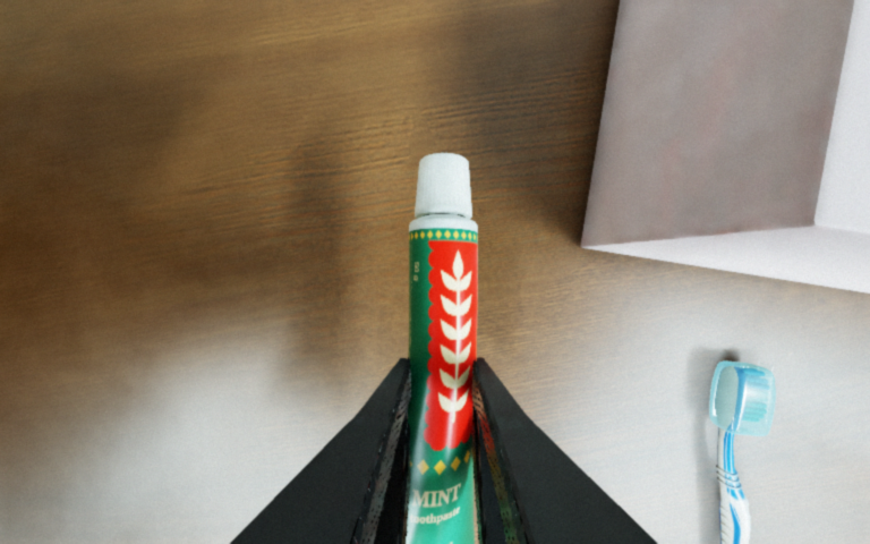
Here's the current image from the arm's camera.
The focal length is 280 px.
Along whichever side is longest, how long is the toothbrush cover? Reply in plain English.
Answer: It's about 3.7 cm long.
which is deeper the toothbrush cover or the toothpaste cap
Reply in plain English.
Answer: The toothbrush cover is the farther one.
